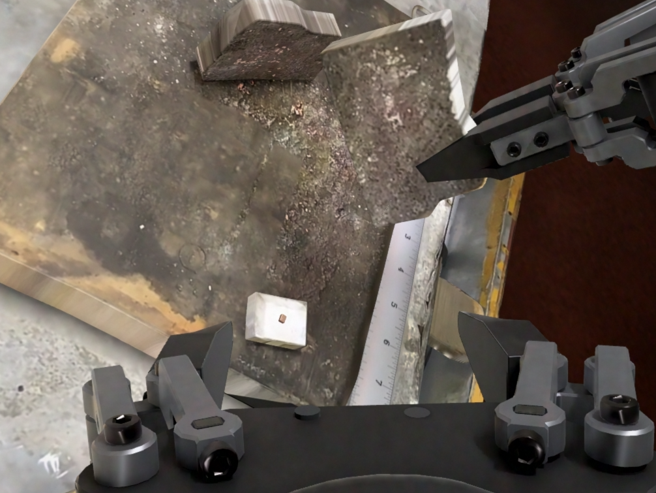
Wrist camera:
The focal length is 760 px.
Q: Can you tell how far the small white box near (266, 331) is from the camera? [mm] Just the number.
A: 360
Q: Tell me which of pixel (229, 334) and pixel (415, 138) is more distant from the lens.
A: pixel (415, 138)
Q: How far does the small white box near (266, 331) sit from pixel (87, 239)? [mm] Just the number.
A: 92
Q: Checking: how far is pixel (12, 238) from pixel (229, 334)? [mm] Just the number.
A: 141
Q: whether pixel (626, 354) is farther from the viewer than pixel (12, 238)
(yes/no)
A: no
